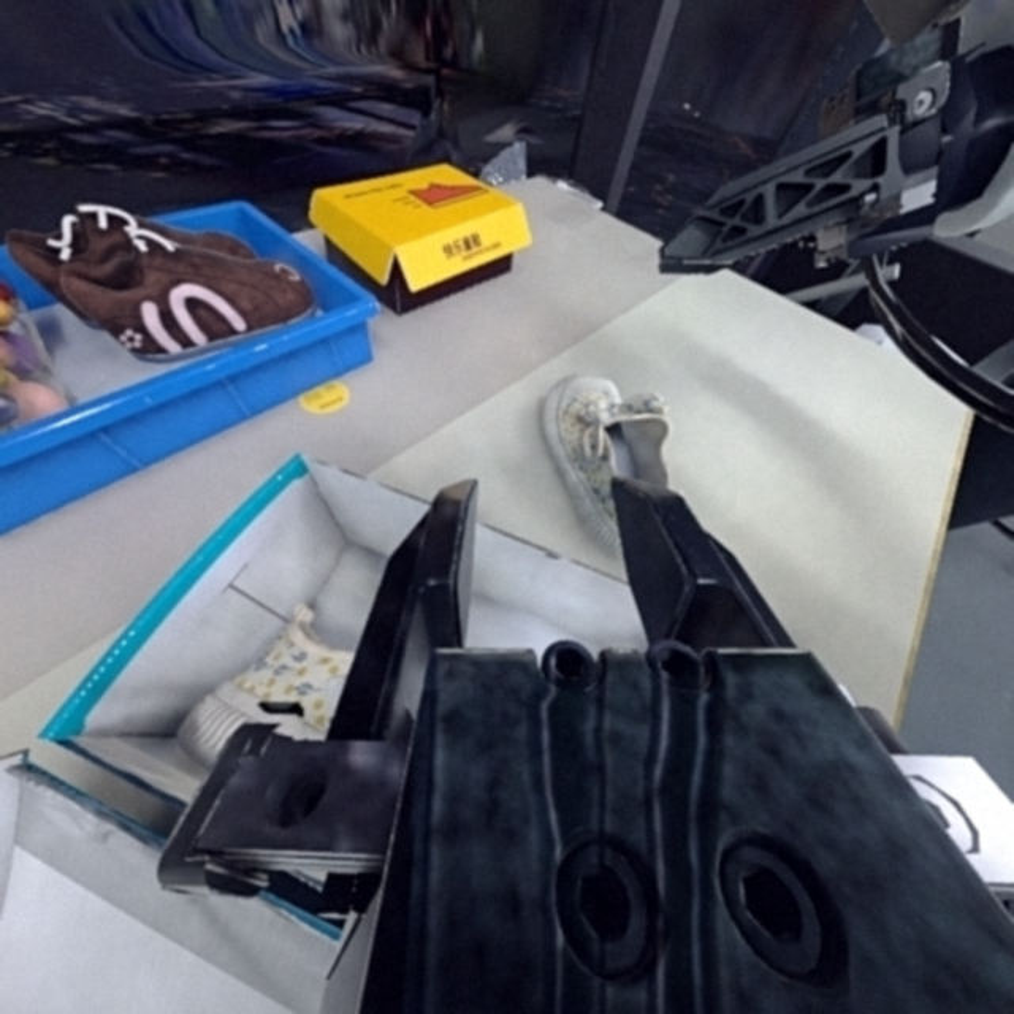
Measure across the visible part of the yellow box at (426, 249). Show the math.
Actual span ≈ 16.6 cm
Opposite edges: (406, 172), (440, 300)
Apparent span = √((440 - 406)² + (300 - 172)²) = 132 px
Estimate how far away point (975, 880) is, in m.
0.021
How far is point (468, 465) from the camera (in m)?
0.313
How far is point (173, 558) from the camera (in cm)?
24.3
